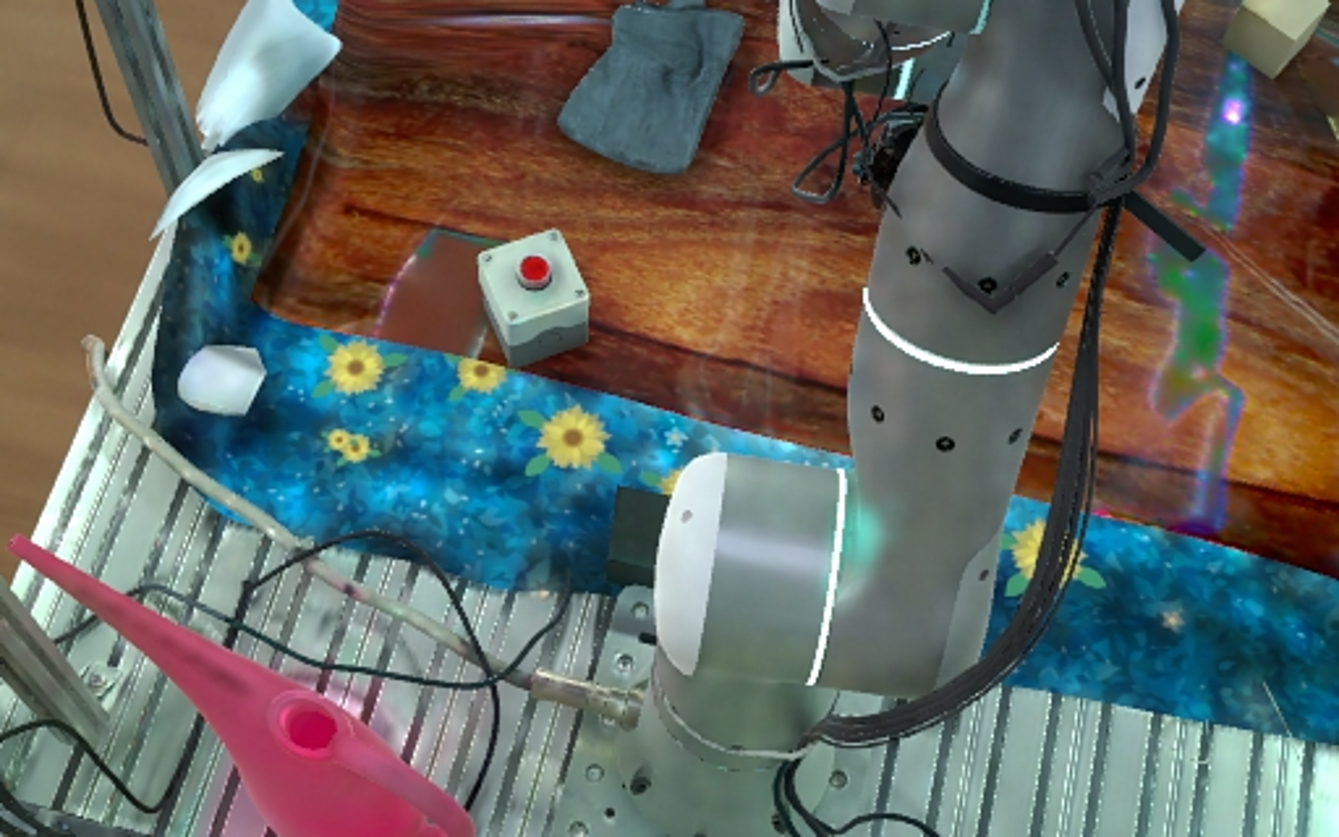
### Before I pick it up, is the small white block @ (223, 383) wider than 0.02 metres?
yep

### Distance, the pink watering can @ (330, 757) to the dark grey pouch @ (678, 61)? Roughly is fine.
0.8 metres

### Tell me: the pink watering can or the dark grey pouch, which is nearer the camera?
the pink watering can

